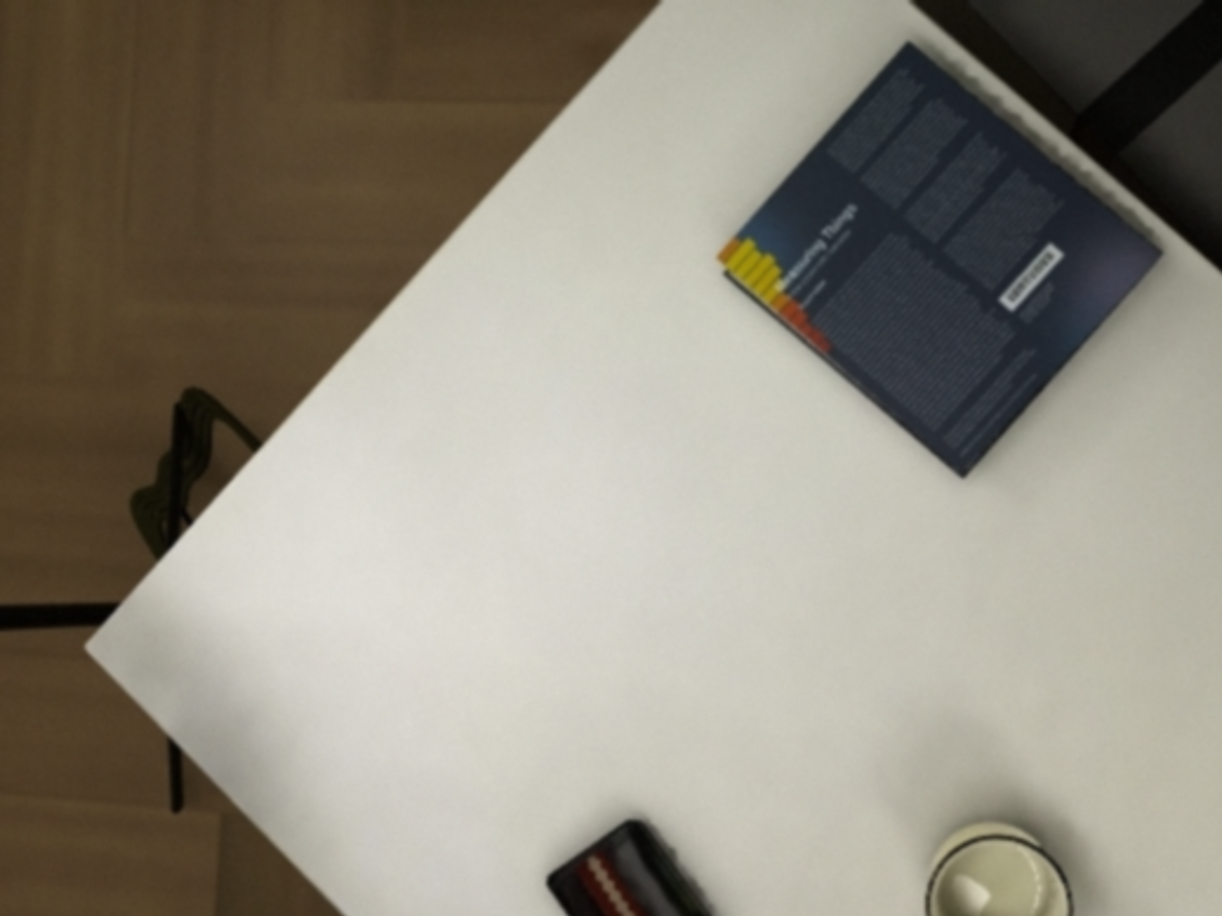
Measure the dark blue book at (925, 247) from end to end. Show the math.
Real size ≈ 23.6 cm
Edges: (811, 150), (1064, 367)
Size in pixels = √((1064 - 811)² + (367 - 150)²) = 333 px
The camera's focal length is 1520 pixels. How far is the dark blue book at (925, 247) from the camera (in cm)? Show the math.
Distance from the camera = focal length × real size / size in pixels = 1520 × 23.6 / 333 = 107.7 cm
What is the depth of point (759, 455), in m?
1.134
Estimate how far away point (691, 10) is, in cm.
114.7
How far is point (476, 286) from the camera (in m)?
1.169
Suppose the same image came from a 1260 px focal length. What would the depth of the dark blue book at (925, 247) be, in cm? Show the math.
Distance from the camera = focal length × real size / size in pixels = 1260 × 23.6 / 333 = 89.3 cm
